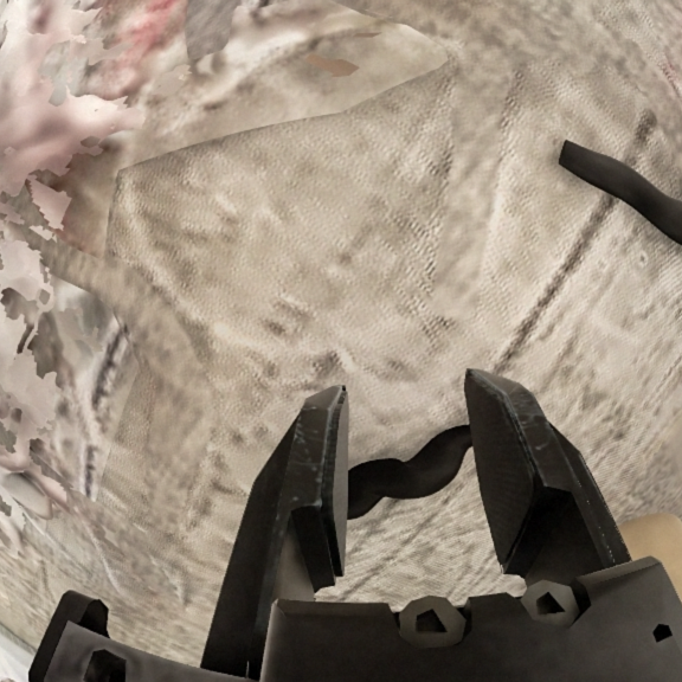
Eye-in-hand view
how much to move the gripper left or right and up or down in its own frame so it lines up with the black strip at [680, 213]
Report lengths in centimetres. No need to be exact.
Right by 9 centimetres, up by 6 centimetres

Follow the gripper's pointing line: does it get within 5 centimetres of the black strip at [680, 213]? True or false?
False

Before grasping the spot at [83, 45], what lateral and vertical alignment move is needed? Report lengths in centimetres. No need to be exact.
Left by 9 centimetres, up by 11 centimetres

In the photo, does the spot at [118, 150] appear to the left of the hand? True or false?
True

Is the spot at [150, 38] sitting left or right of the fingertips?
Left

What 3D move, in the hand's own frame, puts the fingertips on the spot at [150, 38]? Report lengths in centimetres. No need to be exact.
Left by 8 centimetres, up by 11 centimetres, forward by 3 centimetres

